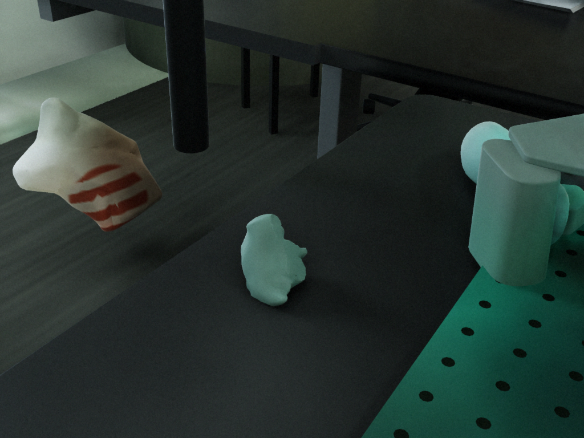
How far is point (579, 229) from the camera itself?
399mm

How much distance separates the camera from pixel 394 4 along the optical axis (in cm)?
96.8

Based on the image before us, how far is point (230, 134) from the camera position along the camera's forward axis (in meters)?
2.26

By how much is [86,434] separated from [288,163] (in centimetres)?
184.2

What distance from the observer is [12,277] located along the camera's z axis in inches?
61.48

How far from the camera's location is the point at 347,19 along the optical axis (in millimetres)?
896

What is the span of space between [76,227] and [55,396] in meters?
1.53

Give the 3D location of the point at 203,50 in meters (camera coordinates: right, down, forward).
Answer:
(-0.063, -0.120, 0.464)

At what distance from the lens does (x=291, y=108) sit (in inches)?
97.42

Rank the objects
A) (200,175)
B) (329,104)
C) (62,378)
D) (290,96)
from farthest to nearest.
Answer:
1. (290,96)
2. (200,175)
3. (329,104)
4. (62,378)

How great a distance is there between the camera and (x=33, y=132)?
2228mm

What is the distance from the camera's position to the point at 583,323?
325mm

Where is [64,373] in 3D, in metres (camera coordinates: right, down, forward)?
(-0.105, 0.071, 0.301)

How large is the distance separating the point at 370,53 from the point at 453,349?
53.4cm

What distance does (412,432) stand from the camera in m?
0.27

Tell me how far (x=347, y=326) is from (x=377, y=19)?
66.1cm

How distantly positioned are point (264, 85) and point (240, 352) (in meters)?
2.42

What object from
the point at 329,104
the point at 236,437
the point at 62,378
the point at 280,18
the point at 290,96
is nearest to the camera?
the point at 236,437

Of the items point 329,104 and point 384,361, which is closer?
point 384,361

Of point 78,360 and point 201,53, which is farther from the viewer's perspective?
point 201,53

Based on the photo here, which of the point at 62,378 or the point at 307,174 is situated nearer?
the point at 62,378

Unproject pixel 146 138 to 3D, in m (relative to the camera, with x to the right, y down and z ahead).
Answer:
(-0.494, -0.271, 2.214)

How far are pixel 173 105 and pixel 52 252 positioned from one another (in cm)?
128.9
